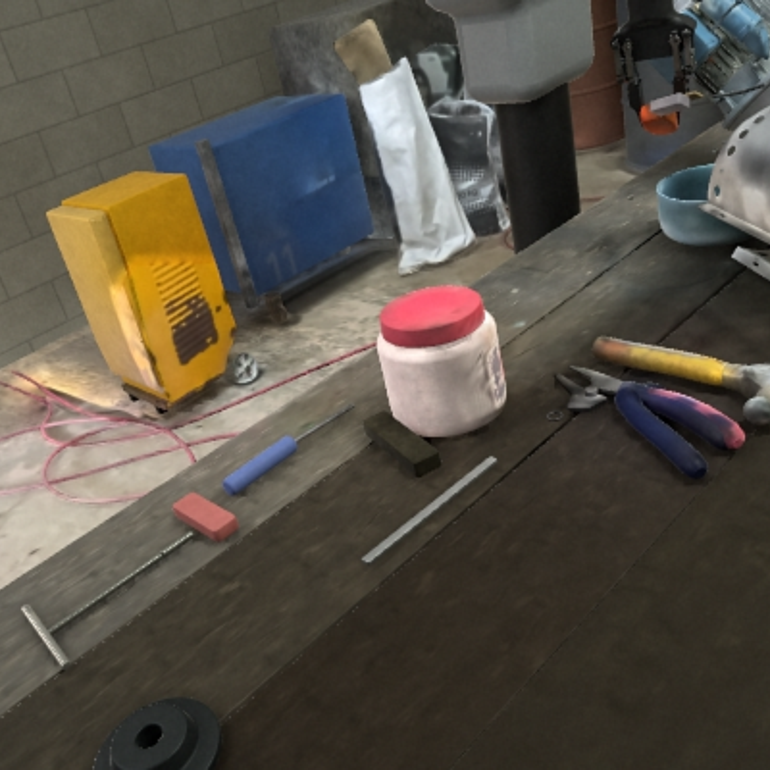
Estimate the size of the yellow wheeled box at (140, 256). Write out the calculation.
Physical span ≈ 75.0 cm
Opposite edges: (110, 181), (194, 393)
Apparent span = √((194 - 110)² + (393 - 181)²) = 228 px
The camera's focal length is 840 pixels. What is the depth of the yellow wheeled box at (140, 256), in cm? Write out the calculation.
Depth = focal length × physical span / apparent span = 840 × 75.0 / 228 = 276.3 cm
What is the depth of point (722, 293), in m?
0.934
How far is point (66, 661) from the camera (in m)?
0.650
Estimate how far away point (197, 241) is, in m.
2.749
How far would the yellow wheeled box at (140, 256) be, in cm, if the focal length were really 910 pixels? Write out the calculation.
Depth = focal length × physical span / apparent span = 910 × 75.0 / 228 = 299.3 cm
